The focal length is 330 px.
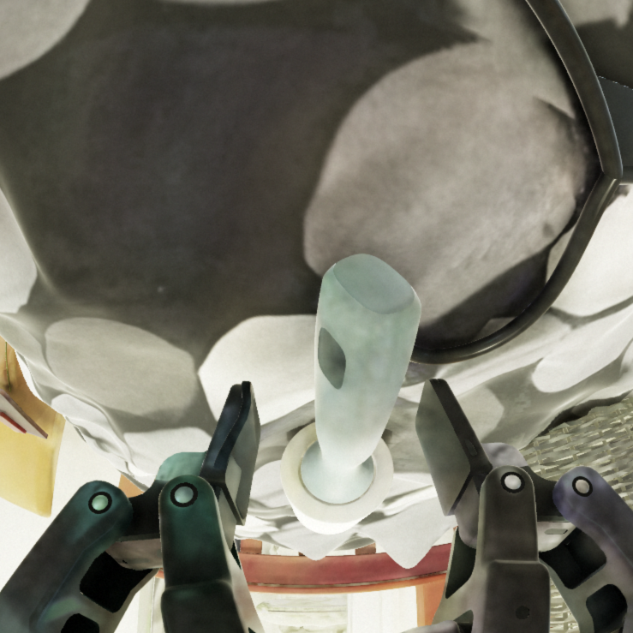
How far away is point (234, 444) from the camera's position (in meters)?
0.069

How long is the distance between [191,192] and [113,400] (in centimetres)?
12.9

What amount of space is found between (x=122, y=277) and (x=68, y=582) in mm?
79

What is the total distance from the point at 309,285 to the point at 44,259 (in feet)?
0.255

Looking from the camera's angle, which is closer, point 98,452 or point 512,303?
point 512,303

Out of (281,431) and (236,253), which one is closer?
(236,253)

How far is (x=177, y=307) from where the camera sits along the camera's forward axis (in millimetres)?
105

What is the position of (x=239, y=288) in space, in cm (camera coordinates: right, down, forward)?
(-2.5, -0.9, 10.3)

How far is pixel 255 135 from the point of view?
0.065 metres

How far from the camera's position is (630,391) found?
0.571 ft

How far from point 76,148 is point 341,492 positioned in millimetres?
168

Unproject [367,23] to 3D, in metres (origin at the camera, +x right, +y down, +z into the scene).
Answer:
(0.009, -0.053, 0.042)

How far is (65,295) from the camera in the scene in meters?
0.078

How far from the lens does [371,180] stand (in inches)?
2.46

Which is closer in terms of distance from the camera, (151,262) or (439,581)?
(151,262)

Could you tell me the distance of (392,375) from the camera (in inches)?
2.72

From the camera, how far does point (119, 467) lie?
0.236 meters
